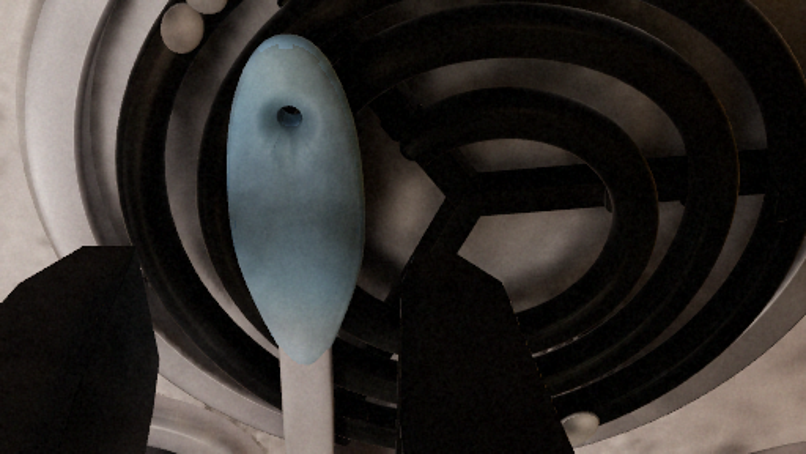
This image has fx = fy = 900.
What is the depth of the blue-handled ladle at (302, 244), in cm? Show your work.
Real size ≈ 1.9 cm
Edges: (232, 244), (363, 244)
Size in the image = 363 - 232 = 131 px
Depth = focal length * real size / size in the image = 900 * 1.9 / 131 = 13.1 cm
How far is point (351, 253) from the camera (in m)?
0.128
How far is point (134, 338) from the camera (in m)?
0.110
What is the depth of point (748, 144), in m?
0.138
